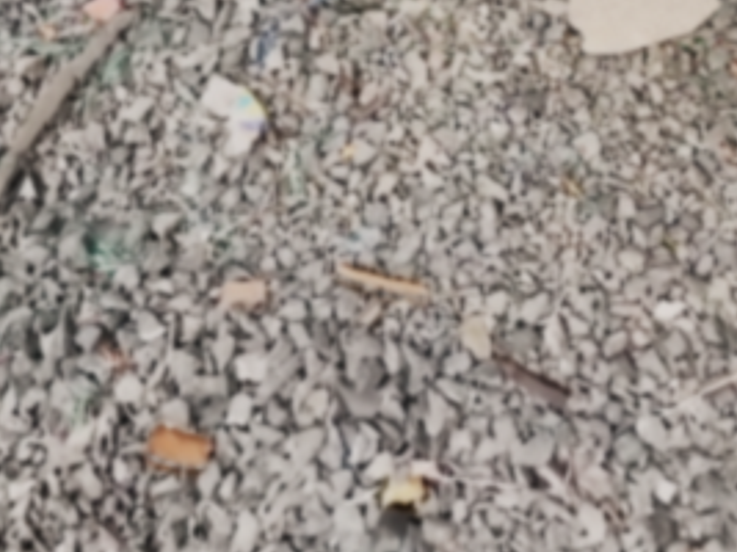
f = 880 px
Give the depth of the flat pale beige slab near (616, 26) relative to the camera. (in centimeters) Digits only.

86.9

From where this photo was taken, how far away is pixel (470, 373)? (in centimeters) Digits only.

82.0

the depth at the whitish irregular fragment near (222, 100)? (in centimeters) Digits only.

88.3

